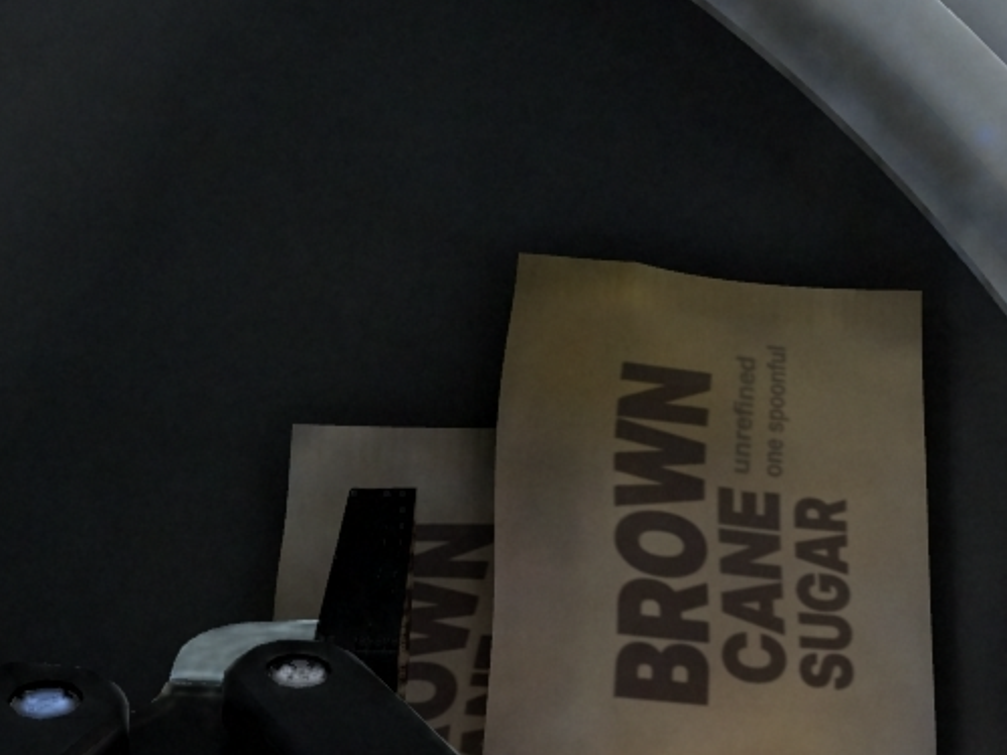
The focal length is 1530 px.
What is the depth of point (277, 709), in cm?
11.2
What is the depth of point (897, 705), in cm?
17.5
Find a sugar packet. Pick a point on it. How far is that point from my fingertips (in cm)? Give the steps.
Where the fingertips would meet: at (718, 562), depth ≈ 17.0 cm
Sugar packet: at (681, 519), depth ≈ 17.6 cm
Forward = object depth - fingertip depth = 17.6 - 17.0 = 0.6 cm
Right of the fingertips ≈ -0.3 cm
Down from the fingertips ≈ -0.5 cm
Total distance = √(forward² + right² + down²) = √(0.6² + (-0.3)² + (-0.5)²) = 0.8 cm
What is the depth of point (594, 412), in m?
0.18
